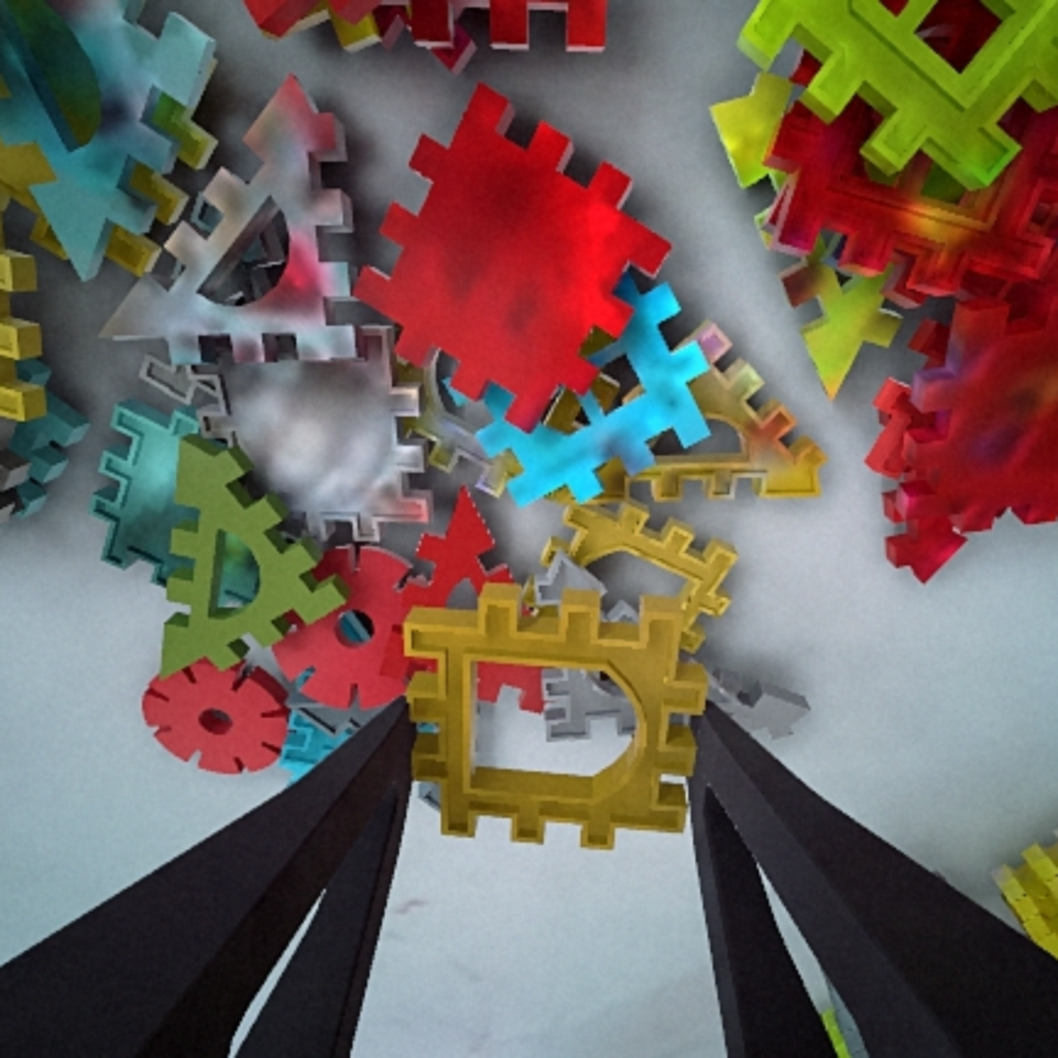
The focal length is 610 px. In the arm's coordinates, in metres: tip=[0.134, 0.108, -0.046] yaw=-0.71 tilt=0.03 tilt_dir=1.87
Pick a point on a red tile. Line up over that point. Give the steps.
Red tile: at (498, 263)
Going straight down, the gripper lands at: (560, 592)
Gap right in the picture ≈ -0.016 m
Gap up in the picture ≈ 0.076 m
Picture right, in the arm's axes = (cos(yaw), sin(yaw)) = (cos(-0.71), sin(-0.71)) = (0.758, -0.652)
Picture up, in the arm's axes = (-sin(yaw), cos(yaw)) = (0.652, 0.758)
Move = gap right · picture right + gap up · picture up = -0.016 · (0.758, -0.652) + 0.076 · (0.652, 0.758) = (0.037, 0.068) m
Target = tip + move = (0.134, 0.108) + (0.037, 0.068) = (0.171, 0.176) m
Distance to move = √(0.037² + 0.068²) = 0.077 m
Lined up before moving (within 0.02 m)? 0.077 ≥ 0.02, so no
